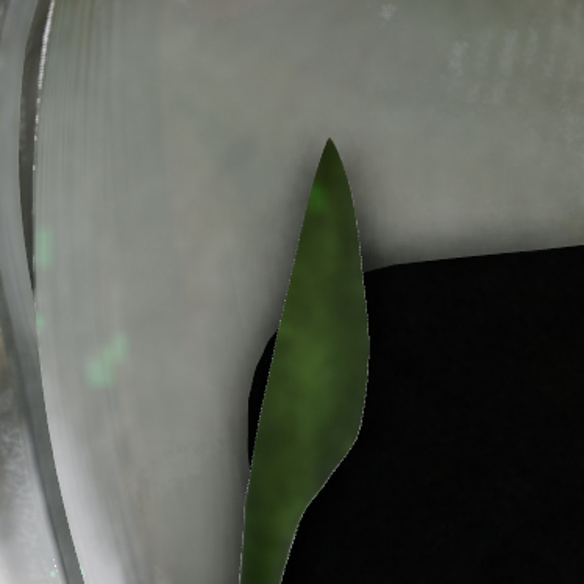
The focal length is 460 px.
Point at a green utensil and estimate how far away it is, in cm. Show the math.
Location: (327, 297)
Opposite edges: (254, 450), (337, 468)
Size in pixels = √((337 − 254)² + (468 − 450)²) = 85 px
True size ≈ 1.8 cm
Distance = focal length × true size / size in pixels = 460 × 1.8 / 85 = 9.7 cm
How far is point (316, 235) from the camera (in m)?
0.096
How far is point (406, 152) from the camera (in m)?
0.117
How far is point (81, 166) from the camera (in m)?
0.117
